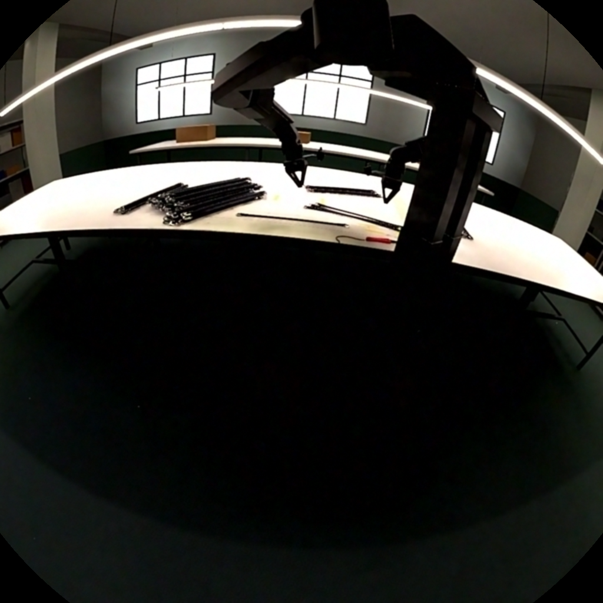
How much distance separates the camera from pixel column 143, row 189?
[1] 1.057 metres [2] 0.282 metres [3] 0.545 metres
1
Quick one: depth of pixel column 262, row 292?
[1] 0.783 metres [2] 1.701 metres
2
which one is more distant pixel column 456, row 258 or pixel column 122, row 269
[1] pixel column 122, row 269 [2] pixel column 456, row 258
1
